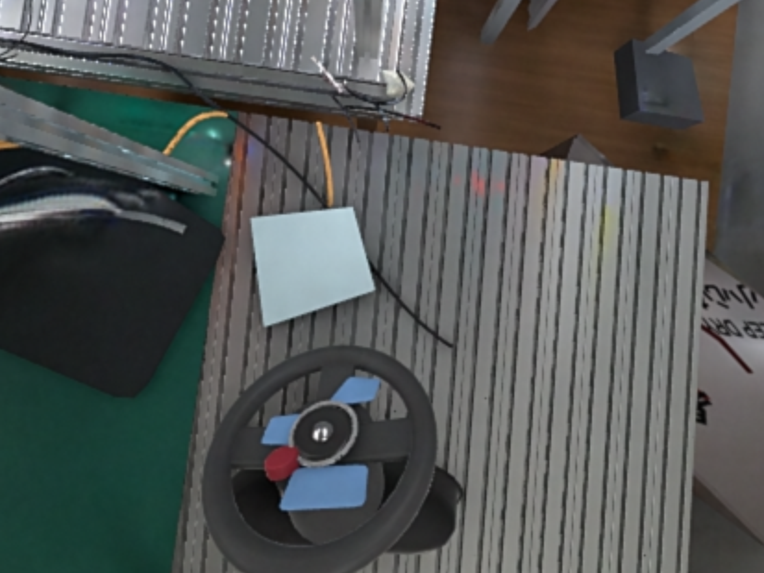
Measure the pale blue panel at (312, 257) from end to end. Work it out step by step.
Real size ≈ 15.0 cm
Edges: (257, 272), (362, 244)
Apparent size = √((362 - 257)² + (272 - 244)²) = 109 px
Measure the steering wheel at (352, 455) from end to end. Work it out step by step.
Real size ≈ 24.1 cm
Edges: (201, 503), (436, 430)
Apparent size = √((436 - 201)² + (503 - 430)²) = 246 px
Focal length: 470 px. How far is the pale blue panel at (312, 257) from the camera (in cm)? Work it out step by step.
Depth = focal length × real size / apparent size = 470 × 15.0 / 109 = 64.7 cm
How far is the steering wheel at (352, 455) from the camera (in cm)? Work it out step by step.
Depth = focal length × real size / apparent size = 470 × 24.1 / 246 = 46.0 cm
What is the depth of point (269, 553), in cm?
41.0
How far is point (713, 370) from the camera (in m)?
1.115
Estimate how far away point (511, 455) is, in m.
0.681
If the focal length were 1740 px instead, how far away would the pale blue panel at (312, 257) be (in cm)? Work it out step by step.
Depth = focal length × real size / apparent size = 1740 × 15.0 / 109 = 239.4 cm
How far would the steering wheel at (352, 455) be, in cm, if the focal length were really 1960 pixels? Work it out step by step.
Depth = focal length × real size / apparent size = 1960 × 24.1 / 246 = 192.0 cm
